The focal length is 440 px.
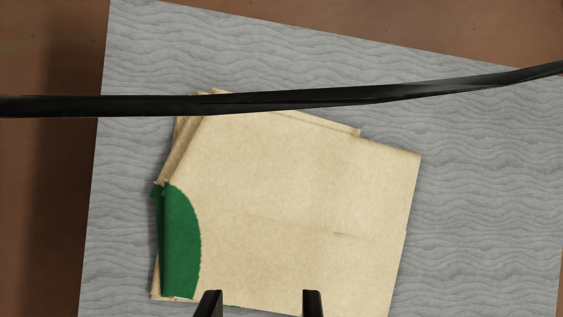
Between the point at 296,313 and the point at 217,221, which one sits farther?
the point at 296,313

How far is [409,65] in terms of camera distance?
1.313 feet

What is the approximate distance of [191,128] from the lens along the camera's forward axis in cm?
33.7

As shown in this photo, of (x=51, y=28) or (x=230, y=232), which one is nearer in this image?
(x=230, y=232)

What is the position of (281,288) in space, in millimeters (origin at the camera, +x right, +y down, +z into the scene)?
(0, 104, 355)

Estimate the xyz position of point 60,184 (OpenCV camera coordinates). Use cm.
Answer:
(-21.2, 2.5, 42.5)

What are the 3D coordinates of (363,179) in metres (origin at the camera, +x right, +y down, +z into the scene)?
(0.067, 0.018, 0.366)

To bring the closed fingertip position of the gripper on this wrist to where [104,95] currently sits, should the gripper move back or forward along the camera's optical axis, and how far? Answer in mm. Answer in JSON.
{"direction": "back", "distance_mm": 22}

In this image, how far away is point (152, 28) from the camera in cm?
34.1

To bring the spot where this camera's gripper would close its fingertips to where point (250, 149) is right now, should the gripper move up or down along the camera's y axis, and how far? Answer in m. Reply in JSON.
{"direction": "up", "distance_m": 0.063}

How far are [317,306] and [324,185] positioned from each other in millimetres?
216

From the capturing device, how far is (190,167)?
326mm

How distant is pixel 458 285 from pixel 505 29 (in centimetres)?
33.2

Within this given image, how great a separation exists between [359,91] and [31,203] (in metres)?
0.379

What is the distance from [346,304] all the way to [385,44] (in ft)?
0.747

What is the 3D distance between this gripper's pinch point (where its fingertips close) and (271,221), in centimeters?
18.8

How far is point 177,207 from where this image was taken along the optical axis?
32.7 cm

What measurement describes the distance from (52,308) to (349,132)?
0.329 meters

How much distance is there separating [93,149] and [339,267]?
0.854 ft

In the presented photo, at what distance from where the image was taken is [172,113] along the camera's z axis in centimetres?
14.0

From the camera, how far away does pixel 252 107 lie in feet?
0.477

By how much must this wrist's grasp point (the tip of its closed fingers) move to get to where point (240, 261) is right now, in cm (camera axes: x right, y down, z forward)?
(-2.5, 2.3, 18.6)

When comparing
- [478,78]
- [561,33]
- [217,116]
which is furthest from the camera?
[561,33]

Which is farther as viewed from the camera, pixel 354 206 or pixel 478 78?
pixel 354 206

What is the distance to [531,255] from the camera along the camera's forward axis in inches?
17.41

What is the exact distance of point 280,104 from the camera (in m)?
0.148

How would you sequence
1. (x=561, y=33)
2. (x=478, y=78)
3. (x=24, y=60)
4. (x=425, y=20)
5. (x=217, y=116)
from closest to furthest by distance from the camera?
(x=478, y=78) < (x=217, y=116) < (x=24, y=60) < (x=425, y=20) < (x=561, y=33)
